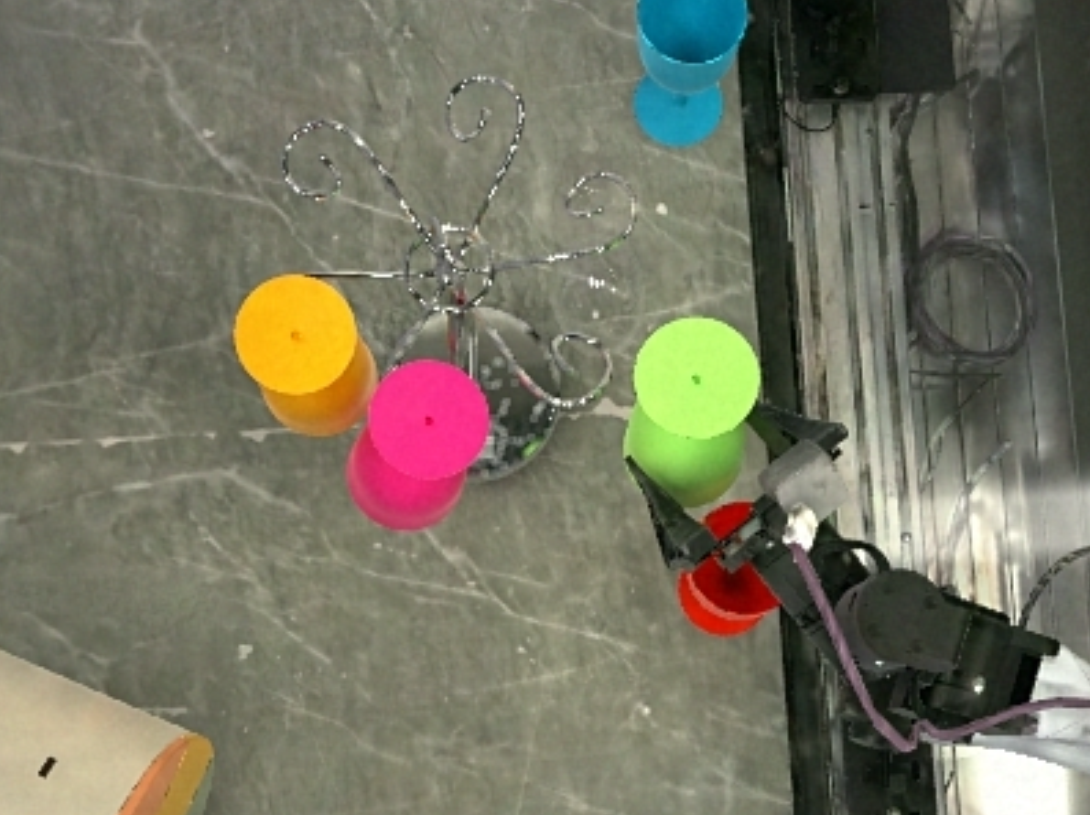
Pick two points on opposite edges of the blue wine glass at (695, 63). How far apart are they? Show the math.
Actual size ≈ 6.9 cm
Edges: (642, 62), (732, 65)
Apparent size = √((732 - 642)² + (65 - 62)²) = 90 px
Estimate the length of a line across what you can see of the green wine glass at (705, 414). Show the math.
Actual size ≈ 6.5 cm
Edges: (637, 399), (743, 423)
Apparent size = √((743 - 637)² + (423 - 399)²) = 109 px
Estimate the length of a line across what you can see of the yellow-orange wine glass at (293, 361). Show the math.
Actual size ≈ 7.0 cm
Edges: (255, 381), (356, 330)
Apparent size = √((356 - 255)² + (381 - 330)²) = 113 px
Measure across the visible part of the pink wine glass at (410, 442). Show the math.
Actual size ≈ 6.7 cm
Edges: (368, 422), (466, 469)
Apparent size = √((466 - 368)² + (469 - 422)²) = 109 px
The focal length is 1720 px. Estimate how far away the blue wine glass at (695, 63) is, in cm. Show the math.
Distance = focal length × actual size / apparent size = 1720 × 6.9 / 90 = 131.9 cm
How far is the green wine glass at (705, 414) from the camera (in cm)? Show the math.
Distance = focal length × actual size / apparent size = 1720 × 6.5 / 109 = 102.6 cm
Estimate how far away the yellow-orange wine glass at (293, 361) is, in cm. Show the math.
Distance = focal length × actual size / apparent size = 1720 × 7.0 / 113 = 106.5 cm
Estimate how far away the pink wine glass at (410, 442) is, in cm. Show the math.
Distance = focal length × actual size / apparent size = 1720 × 6.7 / 109 = 105.7 cm
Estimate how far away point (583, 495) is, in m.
1.41
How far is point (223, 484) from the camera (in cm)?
140.6
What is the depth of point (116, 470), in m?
1.41
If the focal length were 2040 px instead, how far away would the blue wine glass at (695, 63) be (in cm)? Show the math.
Distance = focal length × actual size / apparent size = 2040 × 6.9 / 90 = 156.4 cm
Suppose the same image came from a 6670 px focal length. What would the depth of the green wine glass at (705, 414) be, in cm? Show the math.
Distance = focal length × actual size / apparent size = 6670 × 6.5 / 109 = 397.8 cm
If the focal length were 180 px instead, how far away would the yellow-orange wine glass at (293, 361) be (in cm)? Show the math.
Distance = focal length × actual size / apparent size = 180 × 7.0 / 113 = 11.2 cm
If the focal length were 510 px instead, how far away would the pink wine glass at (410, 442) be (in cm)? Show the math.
Distance = focal length × actual size / apparent size = 510 × 6.7 / 109 = 31.3 cm
